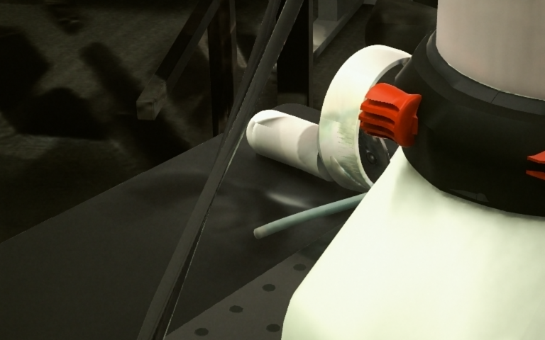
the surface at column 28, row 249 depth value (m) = 0.64
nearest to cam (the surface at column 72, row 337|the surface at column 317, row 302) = surface at column 317, row 302
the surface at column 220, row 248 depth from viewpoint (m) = 0.64
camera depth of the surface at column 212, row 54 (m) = 2.04
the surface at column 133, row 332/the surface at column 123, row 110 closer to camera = surface at column 133, row 332
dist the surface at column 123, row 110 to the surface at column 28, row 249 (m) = 1.96
